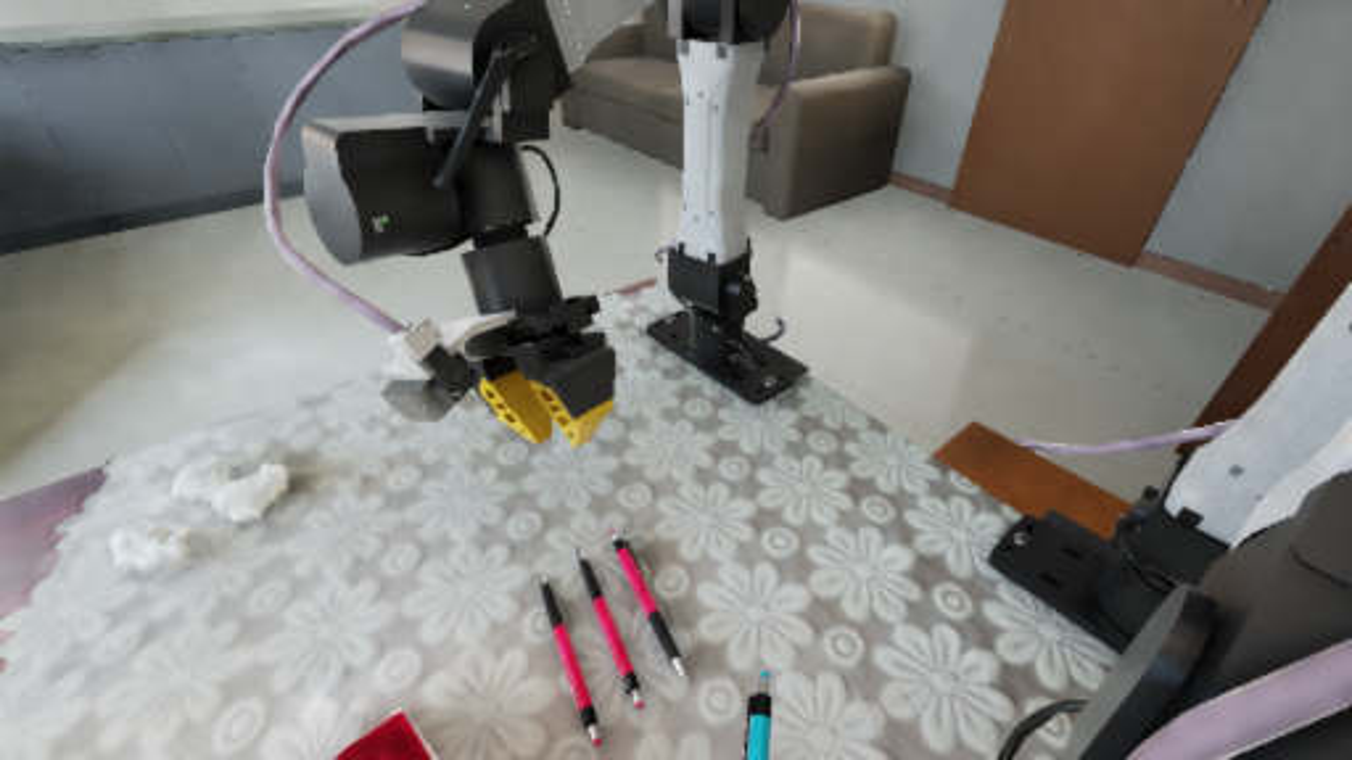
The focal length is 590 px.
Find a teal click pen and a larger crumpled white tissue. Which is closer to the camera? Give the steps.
Teal click pen: pixel (761, 727), depth ≈ 30.2 cm
Larger crumpled white tissue: pixel (207, 484), depth ≈ 55.0 cm
Comparison: 30.2 < 55.0
Closer to the camera: teal click pen
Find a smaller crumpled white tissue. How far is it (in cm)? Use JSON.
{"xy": [135, 552], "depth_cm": 48.8}
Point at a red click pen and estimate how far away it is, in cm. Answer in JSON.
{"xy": [635, 571], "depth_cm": 47.8}
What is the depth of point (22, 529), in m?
0.53
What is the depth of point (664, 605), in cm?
46.4
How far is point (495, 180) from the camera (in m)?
0.36
